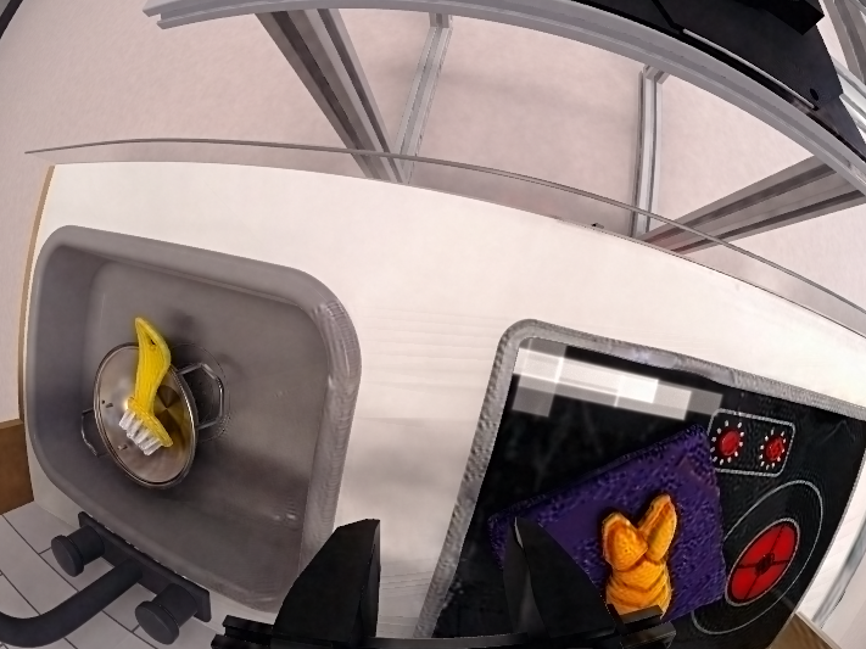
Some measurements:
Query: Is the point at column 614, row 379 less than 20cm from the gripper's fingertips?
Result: Yep.
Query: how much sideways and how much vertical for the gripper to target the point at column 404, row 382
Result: You'd go 1.2cm left and 3.8cm up.
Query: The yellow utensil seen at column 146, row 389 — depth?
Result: The yellow utensil seen at column 146, row 389 sits about 18.6cm away.
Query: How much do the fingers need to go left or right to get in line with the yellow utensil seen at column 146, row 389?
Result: 16.7cm left to line up with the yellow utensil seen at column 146, row 389.
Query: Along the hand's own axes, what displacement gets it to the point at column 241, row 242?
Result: Using the gripper's own axes, the move from the fingertips to the point at column 241, row 242 is 8.6cm left, 9.7cm up and 6.6cm forward.
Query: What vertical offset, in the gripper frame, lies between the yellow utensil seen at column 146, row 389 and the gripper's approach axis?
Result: It's 2.0cm up.
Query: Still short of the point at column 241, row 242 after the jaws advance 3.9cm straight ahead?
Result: Yep.
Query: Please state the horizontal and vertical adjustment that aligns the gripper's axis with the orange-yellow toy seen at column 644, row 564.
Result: The sideways and vertical offset from the gripper's axis to the orange-yellow toy seen at column 644, row 564 is 8.1cm right and 2.8cm down.
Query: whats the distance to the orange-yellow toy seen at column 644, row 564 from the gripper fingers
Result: I'd put it at 8.7cm.
